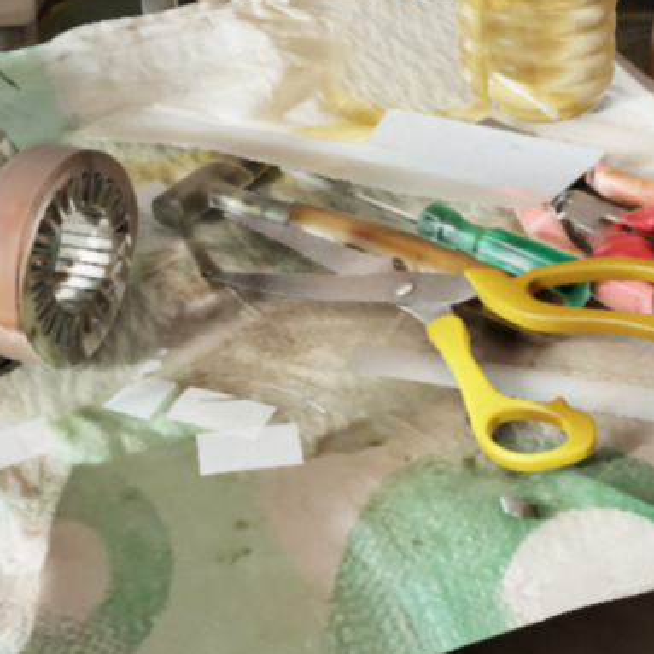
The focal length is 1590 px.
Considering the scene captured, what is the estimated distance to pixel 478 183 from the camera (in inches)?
30.21

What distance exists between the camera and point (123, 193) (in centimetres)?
68.2

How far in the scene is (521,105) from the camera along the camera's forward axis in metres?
0.84

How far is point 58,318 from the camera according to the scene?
653 mm

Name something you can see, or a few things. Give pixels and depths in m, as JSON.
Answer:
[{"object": "yellow ribbed container", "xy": [533, 33], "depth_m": 0.818}, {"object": "yellow handled scissors", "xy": [361, 272], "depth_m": 0.708}, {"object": "red handled pliers", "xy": [572, 214], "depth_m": 0.747}, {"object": "motor stator core", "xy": [60, 313], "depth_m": 0.654}, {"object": "long white sheet", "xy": [403, 154], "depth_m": 0.798}]

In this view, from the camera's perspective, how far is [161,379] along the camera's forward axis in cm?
66.8

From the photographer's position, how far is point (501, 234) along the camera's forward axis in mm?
714

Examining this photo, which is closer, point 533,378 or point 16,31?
point 533,378

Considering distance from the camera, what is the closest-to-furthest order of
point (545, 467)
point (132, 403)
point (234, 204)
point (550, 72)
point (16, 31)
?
point (545, 467), point (132, 403), point (234, 204), point (550, 72), point (16, 31)

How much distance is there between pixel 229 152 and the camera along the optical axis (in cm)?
78.4

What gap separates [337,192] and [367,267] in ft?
0.27

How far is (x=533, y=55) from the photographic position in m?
0.82

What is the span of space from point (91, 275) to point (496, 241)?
0.18 metres

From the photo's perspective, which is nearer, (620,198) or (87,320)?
(87,320)

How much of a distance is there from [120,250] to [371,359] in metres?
0.12

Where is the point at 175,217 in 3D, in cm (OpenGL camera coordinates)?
(-7.3, 5.2, -76.2)

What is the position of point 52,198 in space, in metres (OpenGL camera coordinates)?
(-0.109, 0.051, -0.636)

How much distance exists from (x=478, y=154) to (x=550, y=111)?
69mm
